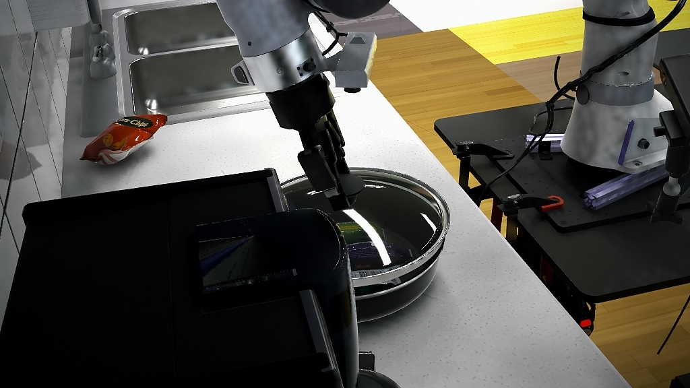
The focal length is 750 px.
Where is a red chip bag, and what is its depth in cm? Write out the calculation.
Position in the image: (111, 147)
Edges: (88, 160), (160, 113)
Size in the image = √((160 - 88)² + (160 - 113)²) = 86 px
True size ≈ 14.9 cm
Depth = focal length · true size / size in the image = 750 · 14.9 / 86 = 129.9 cm
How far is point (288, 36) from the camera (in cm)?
84.3
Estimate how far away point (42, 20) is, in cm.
132.5
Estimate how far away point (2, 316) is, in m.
0.727
